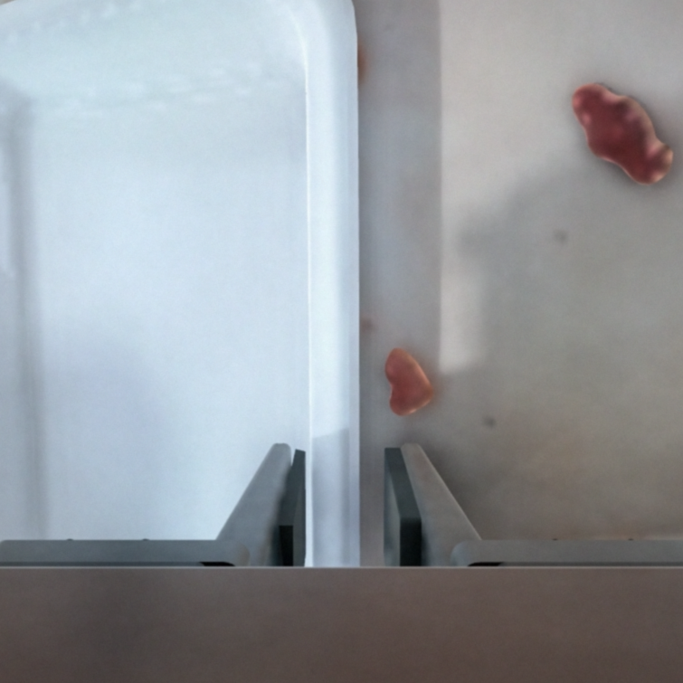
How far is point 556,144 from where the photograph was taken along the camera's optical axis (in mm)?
140

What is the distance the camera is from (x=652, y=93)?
5.12 inches

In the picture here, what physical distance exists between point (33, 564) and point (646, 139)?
0.105 meters

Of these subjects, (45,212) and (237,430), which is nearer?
(237,430)

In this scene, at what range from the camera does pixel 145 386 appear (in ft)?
0.678

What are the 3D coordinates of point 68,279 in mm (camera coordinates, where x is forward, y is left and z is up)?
(222, 73, 17)

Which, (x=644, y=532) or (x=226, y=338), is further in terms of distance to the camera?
(x=226, y=338)

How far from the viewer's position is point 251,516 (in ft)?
0.381

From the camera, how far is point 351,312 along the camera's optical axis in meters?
0.142

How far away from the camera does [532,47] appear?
14.1 cm

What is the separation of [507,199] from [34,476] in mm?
162

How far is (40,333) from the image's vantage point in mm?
232

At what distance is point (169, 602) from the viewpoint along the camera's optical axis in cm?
6.2

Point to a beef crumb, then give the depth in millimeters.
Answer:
(612,142), 131 millimeters

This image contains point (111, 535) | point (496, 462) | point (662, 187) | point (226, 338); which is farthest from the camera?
point (111, 535)

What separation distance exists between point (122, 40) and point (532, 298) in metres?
0.105

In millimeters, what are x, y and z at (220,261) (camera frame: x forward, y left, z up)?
(187, 27, 18)
